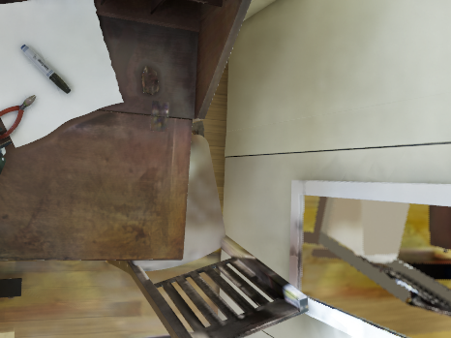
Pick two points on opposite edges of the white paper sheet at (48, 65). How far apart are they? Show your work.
True span ≈ 27.5 cm
Edges: (20, 1), (71, 119)
Span in the image = √((71 − 20)² + (119 − 1)²) = 129 px
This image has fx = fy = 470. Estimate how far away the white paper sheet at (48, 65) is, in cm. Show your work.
Depth = focal length × true span / span in the image = 470 × 27.5 / 129 = 100.2 cm
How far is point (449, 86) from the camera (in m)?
1.015
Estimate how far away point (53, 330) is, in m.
1.741
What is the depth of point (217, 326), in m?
1.107
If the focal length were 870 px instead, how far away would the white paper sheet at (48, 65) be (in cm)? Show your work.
Depth = focal length × true span / span in the image = 870 × 27.5 / 129 = 185.5 cm
